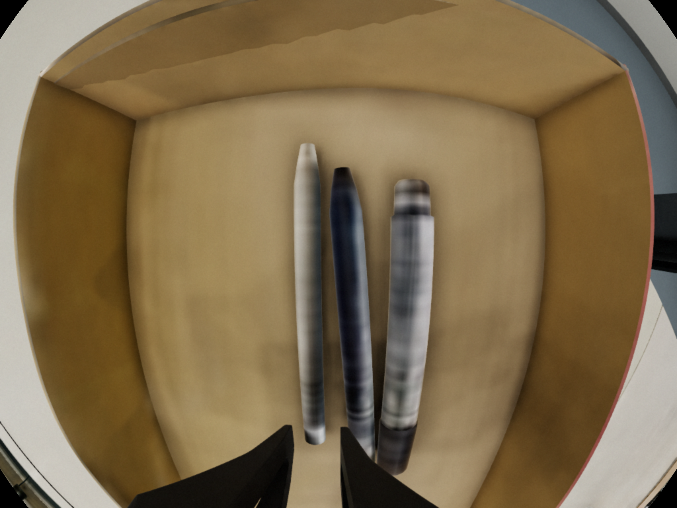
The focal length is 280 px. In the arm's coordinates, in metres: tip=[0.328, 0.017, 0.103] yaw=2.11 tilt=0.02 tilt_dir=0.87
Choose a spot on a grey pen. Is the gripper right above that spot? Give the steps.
Grey pen: at (308, 274)
Spot straight below the gripper: (318, 415)
Error right in the picture ≈ -0.003 m
Error up in the picture ≈ 0.067 m
Picture right, in the arm's axes = (cos(yaw), sin(yaw)) = (cos(2.11), sin(2.11)) = (-0.513, 0.858)
Picture up, in the arm's axes = (-sin(yaw), cos(yaw)) = (-0.858, -0.513)
Move = error right · picture right + error up · picture up = -0.003 · (-0.513, 0.858) + 0.067 · (-0.858, -0.513) = (-0.056, -0.037) m
Goal = tip + move = (0.328, 0.017) + (-0.056, -0.037) = (0.272, -0.020) m
Length of the move = √((-0.056)² + (-0.037)²) = 0.067 m
Lined up (within 0.02 m)? 0.067 ≥ 0.02, so no
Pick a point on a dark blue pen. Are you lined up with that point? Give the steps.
Dark blue pen: at (356, 372)
Spot straight below the gripper: (318, 415)
Error right in the picture ≈ 0.016 m
Error up in the picture ≈ 0.025 m
Picture right, in the arm's axes = (cos(yaw), sin(yaw)) = (cos(2.11), sin(2.11)) = (-0.513, 0.858)
Picture up, in the arm's axes = (-sin(yaw), cos(yaw)) = (-0.858, -0.513)
Move = error right · picture right + error up · picture up = 0.016 · (-0.513, 0.858) + 0.025 · (-0.858, -0.513) = (-0.030, 0.001) m
Goal = tip + move = (0.328, 0.017) + (-0.030, 0.001) = (0.298, 0.018) m
Length of the move = √((-0.030)² + 0.001²) = 0.030 m
Lined up (within 0.02 m)? 0.030 ≥ 0.02, so no
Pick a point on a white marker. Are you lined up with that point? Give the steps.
White marker: at (398, 390)
Spot straight below the gripper: (318, 415)
Error right in the picture ≈ 0.034 m
Error up in the picture ≈ 0.018 m
Picture right, in the arm's axes = (cos(yaw), sin(yaw)) = (cos(2.11), sin(2.11)) = (-0.513, 0.858)
Picture up, in the arm's axes = (-sin(yaw), cos(yaw)) = (-0.858, -0.513)
Move = error right · picture right + error up · picture up = 0.034 · (-0.513, 0.858) + 0.018 · (-0.858, -0.513) = (-0.033, 0.020) m
Goal = tip + move = (0.328, 0.017) + (-0.033, 0.020) = (0.295, 0.037) m
Length of the move = √((-0.033)² + 0.020²) = 0.039 m
Lined up (within 0.02 m)? 0.039 ≥ 0.02, so no
